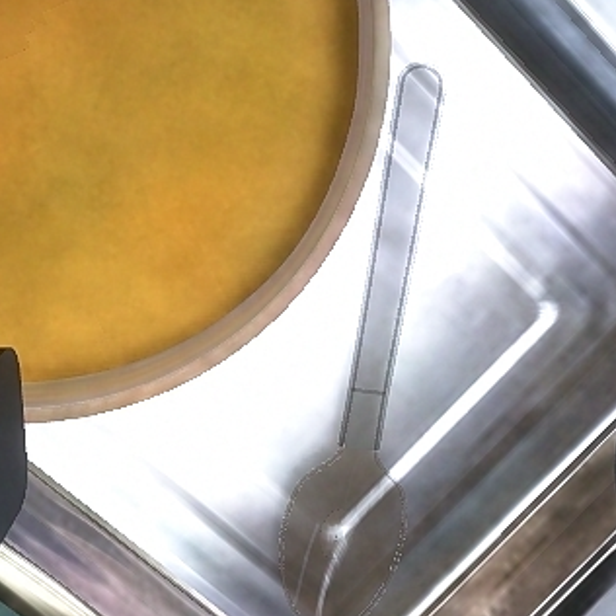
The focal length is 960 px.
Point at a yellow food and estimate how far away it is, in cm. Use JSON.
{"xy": [231, 47], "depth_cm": 15.5}
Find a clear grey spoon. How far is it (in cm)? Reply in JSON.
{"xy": [363, 492], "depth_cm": 22.2}
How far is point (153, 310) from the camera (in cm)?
16.3
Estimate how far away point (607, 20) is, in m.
0.191
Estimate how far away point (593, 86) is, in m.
0.201
